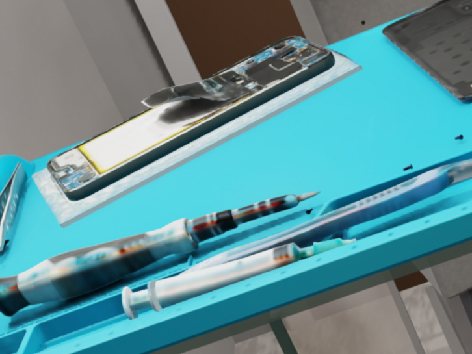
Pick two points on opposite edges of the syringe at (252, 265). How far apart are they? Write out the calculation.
Actual size ≈ 9.8 cm
Opposite edges: (122, 304), (343, 239)
Size in the image = √((343 − 122)² + (304 − 239)²) = 230 px
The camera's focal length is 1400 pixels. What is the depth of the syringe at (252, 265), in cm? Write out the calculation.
Depth = focal length × actual size / size in the image = 1400 × 9.8 / 230 = 59.7 cm
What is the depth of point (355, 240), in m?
0.576
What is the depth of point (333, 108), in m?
0.743
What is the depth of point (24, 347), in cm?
60.7
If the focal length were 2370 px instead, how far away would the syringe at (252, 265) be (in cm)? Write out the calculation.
Depth = focal length × actual size / size in the image = 2370 × 9.8 / 230 = 101.0 cm
